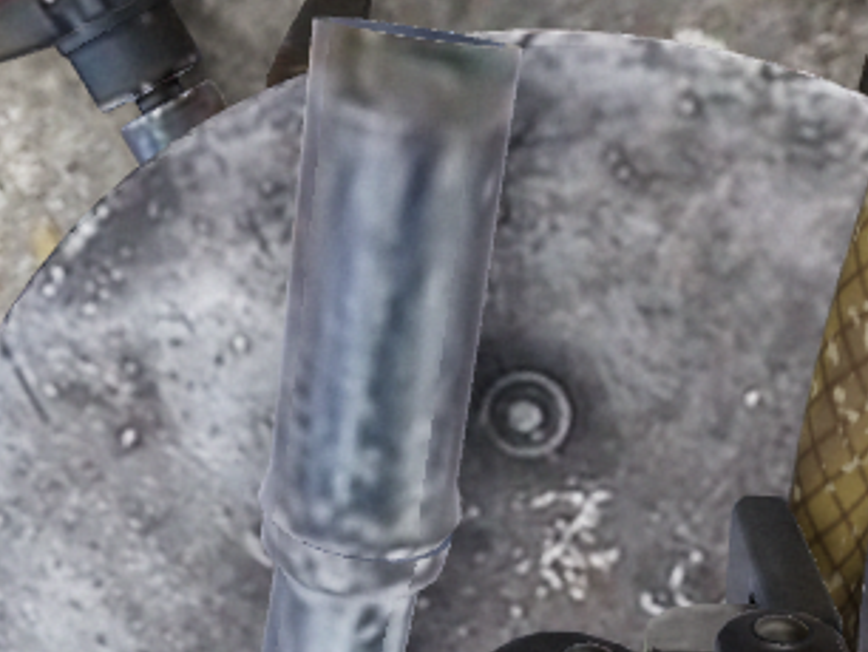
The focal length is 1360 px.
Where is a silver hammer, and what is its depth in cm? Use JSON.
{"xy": [364, 177], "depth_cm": 18.4}
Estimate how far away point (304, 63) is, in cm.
36.9
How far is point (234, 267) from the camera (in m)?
0.218
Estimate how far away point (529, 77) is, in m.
0.206
